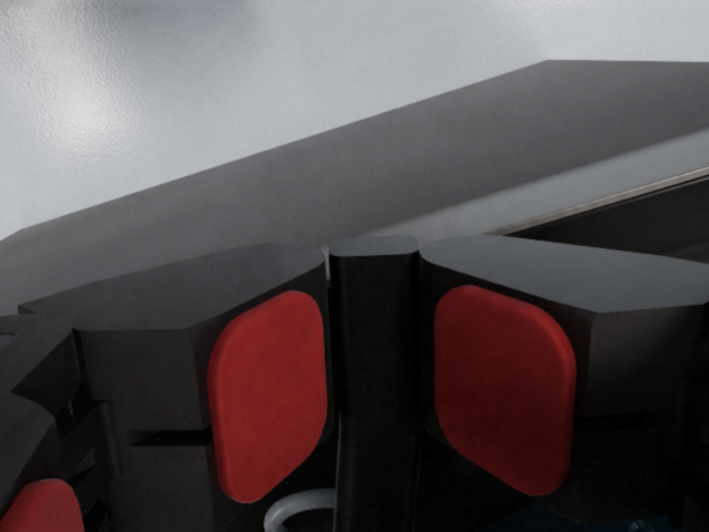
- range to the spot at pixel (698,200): 162 mm
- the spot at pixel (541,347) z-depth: 103 mm
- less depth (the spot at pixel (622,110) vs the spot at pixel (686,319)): the spot at pixel (686,319)
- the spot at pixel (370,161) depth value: 507 mm
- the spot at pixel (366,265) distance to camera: 132 mm
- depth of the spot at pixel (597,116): 406 mm
